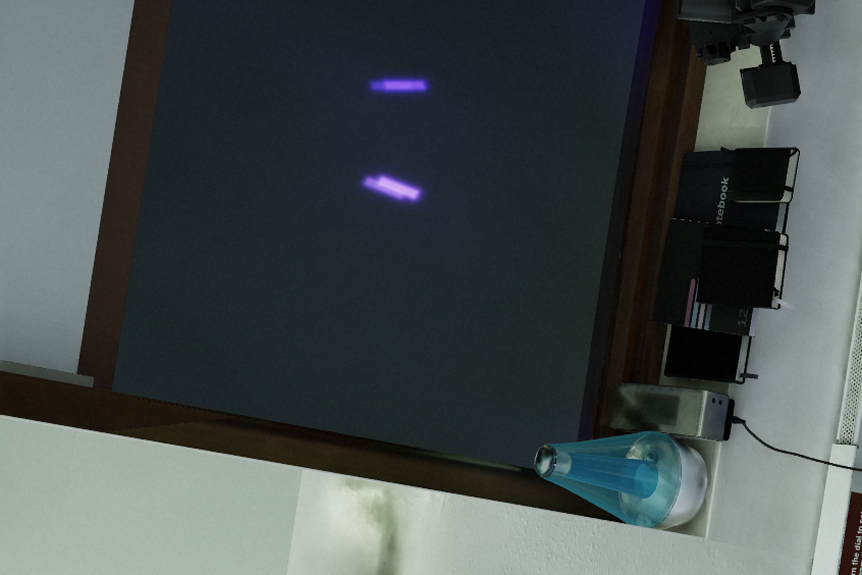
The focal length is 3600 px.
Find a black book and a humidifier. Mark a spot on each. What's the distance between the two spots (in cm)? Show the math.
Black book: pixel (745, 283), depth ~ 441.1 cm
Humidifier: pixel (653, 480), depth ~ 442.5 cm
Gap in the image plane ~ 26.6 cm
Depth gap = 442.5 - 441.1 = 1.4 cm
Straight-line distance = sqrt(gap in the image plane**2 + depth gap**2) = sqrt(26.6**2 + 1.4**2) = 26.6 cm
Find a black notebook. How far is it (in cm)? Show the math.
Location: (764, 165)
Edge pixels: (760, 148), (760, 203)
Size in pixels = 203 - 148 = 55 px
Physical size ~ 6.9 cm
Distance = focal length * physical size / size in pixels = 3600 * 6.9 / 55 = 451.6 cm
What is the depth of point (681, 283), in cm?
453.5
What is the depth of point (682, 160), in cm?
459.1
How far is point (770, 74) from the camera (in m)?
4.050
